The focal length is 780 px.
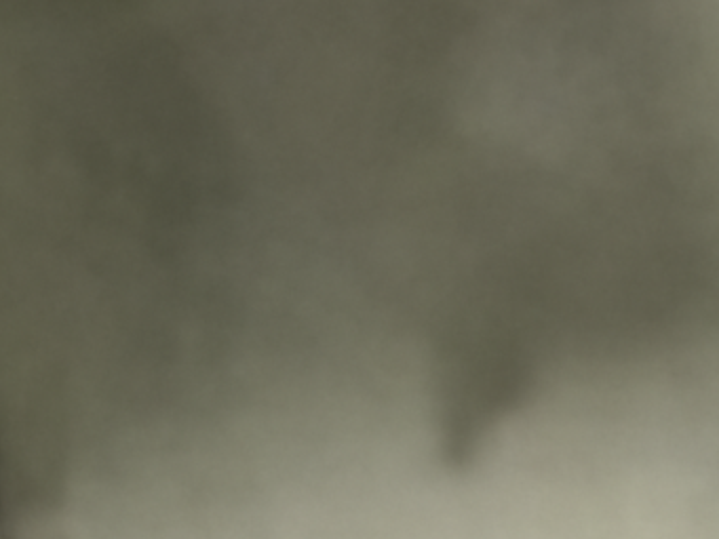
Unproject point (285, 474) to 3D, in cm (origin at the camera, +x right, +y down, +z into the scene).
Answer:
(-1.1, 3.0, 11.2)

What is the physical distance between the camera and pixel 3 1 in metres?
0.11

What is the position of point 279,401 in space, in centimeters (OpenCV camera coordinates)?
(-1.2, 2.0, 11.3)

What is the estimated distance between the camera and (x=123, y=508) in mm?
105

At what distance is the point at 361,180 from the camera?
0.394 feet

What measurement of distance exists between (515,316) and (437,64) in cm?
4.0

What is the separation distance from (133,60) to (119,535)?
0.07 meters

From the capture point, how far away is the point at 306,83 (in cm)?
11.9

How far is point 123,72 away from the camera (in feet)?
0.37

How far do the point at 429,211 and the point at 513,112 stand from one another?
0.066 ft

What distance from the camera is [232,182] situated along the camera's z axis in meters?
0.12

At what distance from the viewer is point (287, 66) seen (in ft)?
0.39

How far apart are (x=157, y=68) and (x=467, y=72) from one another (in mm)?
46

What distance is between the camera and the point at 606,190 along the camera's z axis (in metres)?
0.13

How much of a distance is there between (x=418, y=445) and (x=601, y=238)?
4.3cm

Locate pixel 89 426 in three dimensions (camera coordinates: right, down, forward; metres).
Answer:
(-0.039, 0.022, 0.105)

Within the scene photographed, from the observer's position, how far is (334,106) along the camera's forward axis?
0.12 meters
